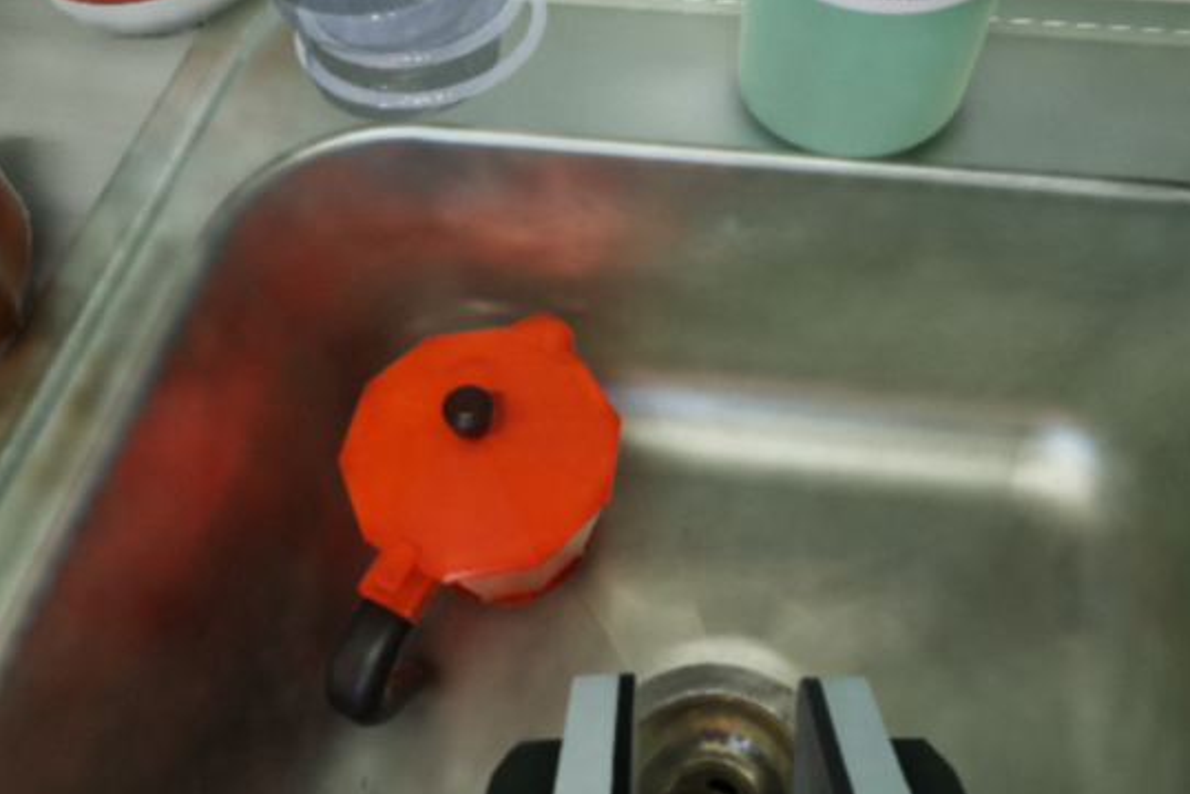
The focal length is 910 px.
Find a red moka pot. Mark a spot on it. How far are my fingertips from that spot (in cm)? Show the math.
Where the fingertips would meet: pixel (721, 748), depth ≈ 9.9 cm
Red moka pot: pixel (500, 512), depth ≈ 32.1 cm
Ahead = object depth - fingertip depth = 32.1 - 9.9 = 22.2 cm
Right of the fingertips ≈ -6.5 cm
Down from the fingertips ≈ 1.8 cm
Distance = √(ahead² + right² + down²) = √(22.2² + (-6.5)² + 1.8²) = 23.2 cm
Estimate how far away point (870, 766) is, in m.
0.080
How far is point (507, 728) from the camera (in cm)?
37.3
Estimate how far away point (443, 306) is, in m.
0.403
